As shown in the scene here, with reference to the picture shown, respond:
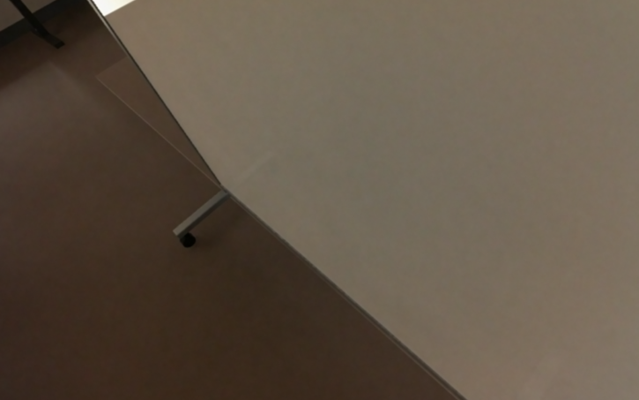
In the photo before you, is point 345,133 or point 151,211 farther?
point 151,211

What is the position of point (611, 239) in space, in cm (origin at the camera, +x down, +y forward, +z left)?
(2.5, 22.3, -18.6)

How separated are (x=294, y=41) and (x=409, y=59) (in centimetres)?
13.3

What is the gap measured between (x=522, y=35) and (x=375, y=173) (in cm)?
22.6

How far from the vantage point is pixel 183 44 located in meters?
0.573

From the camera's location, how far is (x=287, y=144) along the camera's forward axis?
21.10 inches

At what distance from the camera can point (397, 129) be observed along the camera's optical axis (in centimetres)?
30.8

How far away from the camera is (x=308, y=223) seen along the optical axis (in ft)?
2.594

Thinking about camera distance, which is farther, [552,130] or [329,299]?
[329,299]

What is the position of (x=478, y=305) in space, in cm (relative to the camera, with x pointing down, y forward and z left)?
(13.1, 43.3, -19.6)

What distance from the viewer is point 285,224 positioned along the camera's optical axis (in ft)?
3.279

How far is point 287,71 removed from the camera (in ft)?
1.254

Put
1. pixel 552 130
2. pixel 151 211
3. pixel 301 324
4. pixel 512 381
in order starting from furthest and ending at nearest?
pixel 151 211, pixel 301 324, pixel 512 381, pixel 552 130

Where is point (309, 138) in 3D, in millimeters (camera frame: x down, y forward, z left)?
(-80, 460, 13)

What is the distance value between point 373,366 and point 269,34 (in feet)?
3.282

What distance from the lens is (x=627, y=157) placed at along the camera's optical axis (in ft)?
0.594

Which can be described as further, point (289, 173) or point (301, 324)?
point (301, 324)

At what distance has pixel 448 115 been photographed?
25.3 centimetres

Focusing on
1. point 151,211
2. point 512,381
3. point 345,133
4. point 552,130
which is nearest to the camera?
point 552,130

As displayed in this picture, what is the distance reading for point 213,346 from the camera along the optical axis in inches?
47.31

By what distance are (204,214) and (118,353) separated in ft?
1.886

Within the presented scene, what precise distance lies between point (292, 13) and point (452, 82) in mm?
159

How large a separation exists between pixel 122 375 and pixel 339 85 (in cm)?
132.8
